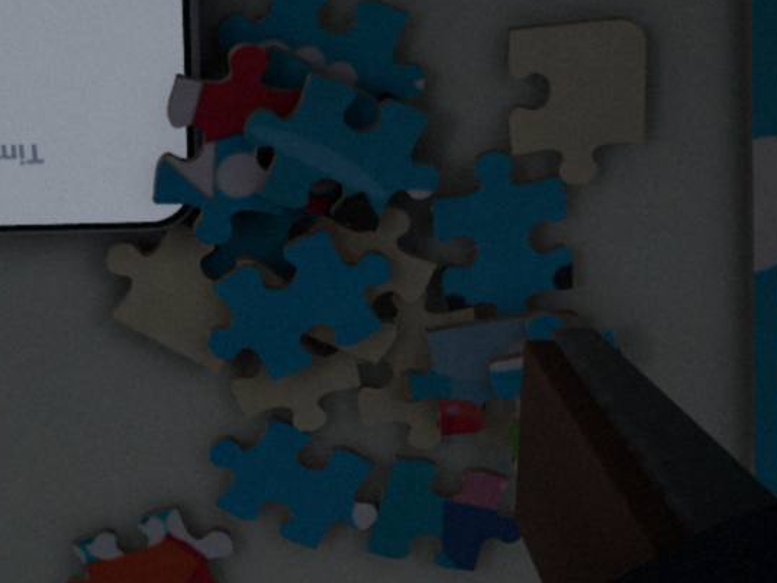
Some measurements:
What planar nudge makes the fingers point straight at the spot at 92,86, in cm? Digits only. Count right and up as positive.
-1.8, 1.3
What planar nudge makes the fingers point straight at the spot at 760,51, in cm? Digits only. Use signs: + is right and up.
11.5, 1.9
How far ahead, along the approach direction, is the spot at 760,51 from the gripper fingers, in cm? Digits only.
15.8
